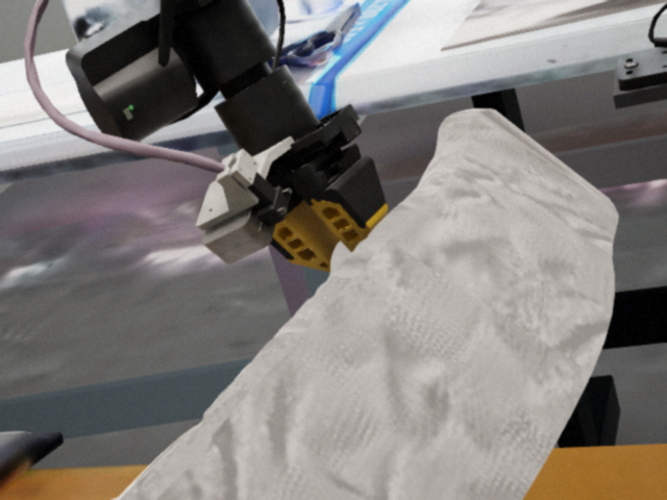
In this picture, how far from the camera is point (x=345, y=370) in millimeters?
846 mm
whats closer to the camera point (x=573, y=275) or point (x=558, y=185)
Point (x=573, y=275)
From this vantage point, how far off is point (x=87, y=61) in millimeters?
833 mm
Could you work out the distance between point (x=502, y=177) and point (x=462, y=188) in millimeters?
90 mm
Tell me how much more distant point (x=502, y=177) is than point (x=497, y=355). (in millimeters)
151 mm
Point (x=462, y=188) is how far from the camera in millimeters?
944 mm
